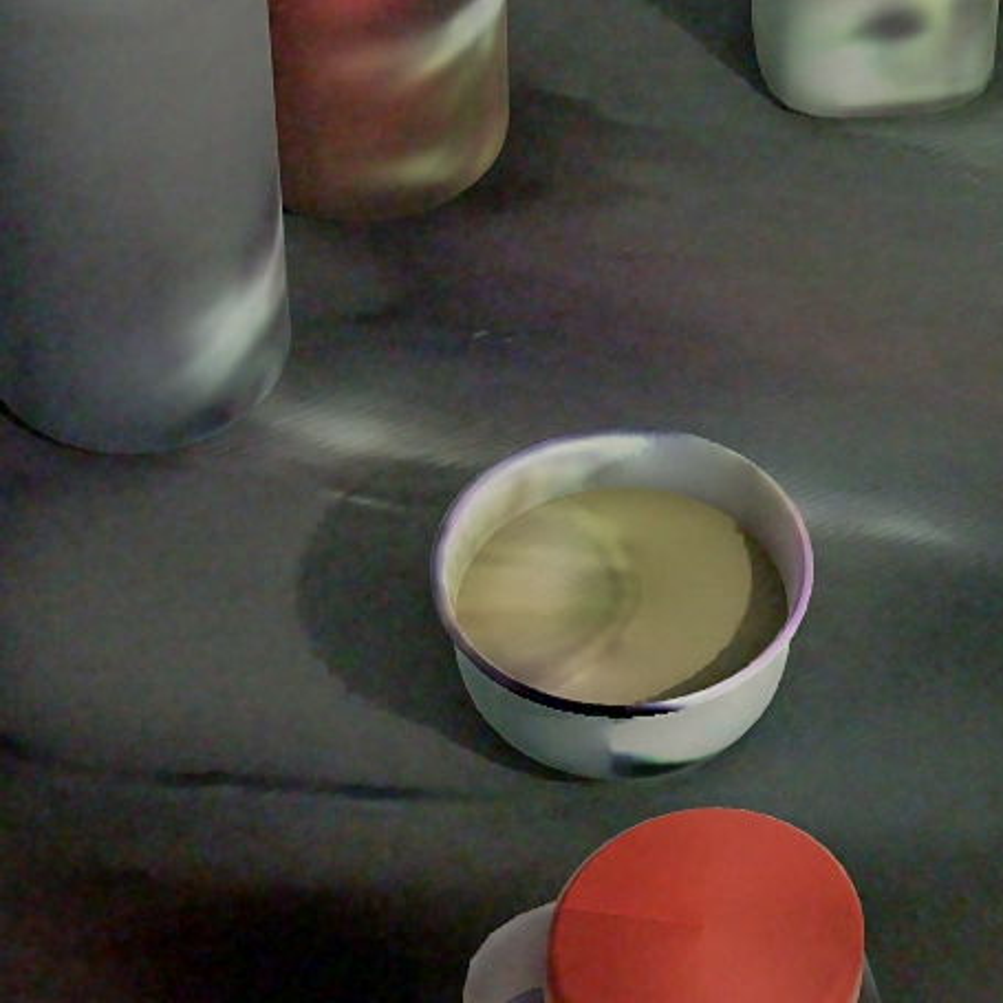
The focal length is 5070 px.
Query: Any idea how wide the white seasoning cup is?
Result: Approximately 0.11 m
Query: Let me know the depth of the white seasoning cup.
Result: Approximately 1.54 m
